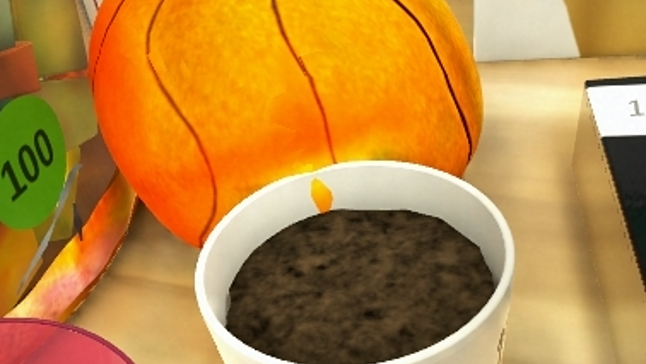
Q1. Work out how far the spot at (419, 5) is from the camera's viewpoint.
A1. 26.6 centimeters

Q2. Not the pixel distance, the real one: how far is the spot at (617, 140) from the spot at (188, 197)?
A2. 13.7 centimeters

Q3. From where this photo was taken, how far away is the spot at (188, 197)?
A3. 25.6 centimeters

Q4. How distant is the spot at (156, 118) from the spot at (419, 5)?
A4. 9.2 centimeters

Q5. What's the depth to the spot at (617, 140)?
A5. 26.3 centimeters

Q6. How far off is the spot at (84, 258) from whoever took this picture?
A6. 29.1 centimeters

